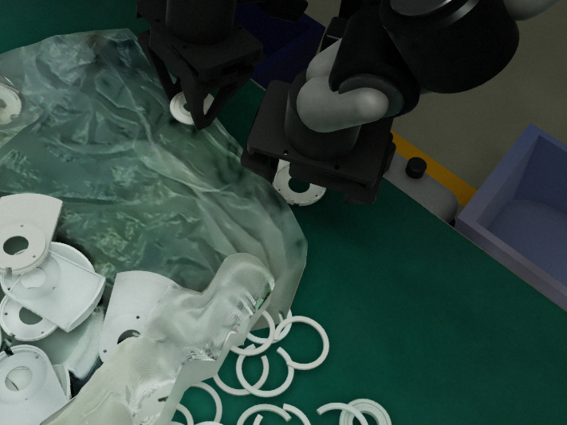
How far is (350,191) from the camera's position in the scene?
55.3cm

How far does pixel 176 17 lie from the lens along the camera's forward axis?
1.844 feet

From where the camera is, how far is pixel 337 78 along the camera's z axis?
442mm

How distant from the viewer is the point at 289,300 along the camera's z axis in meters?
0.620

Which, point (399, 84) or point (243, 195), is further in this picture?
point (243, 195)

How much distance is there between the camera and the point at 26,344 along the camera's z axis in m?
0.582

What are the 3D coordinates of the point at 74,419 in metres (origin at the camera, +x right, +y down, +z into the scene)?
(-0.134, 0.133, 0.451)

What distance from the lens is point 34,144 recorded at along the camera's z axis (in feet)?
2.284

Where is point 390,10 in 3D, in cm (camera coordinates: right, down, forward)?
(5.9, -11.3, 39.5)

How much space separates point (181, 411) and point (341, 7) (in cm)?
76.8

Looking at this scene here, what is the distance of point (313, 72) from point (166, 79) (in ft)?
0.674

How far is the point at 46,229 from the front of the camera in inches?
24.55

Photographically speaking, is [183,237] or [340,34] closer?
[340,34]

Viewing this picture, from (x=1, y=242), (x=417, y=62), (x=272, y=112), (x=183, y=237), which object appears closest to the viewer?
(x=417, y=62)

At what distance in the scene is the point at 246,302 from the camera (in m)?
0.589

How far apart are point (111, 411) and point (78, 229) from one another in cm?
21.0

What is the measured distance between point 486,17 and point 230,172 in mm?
347
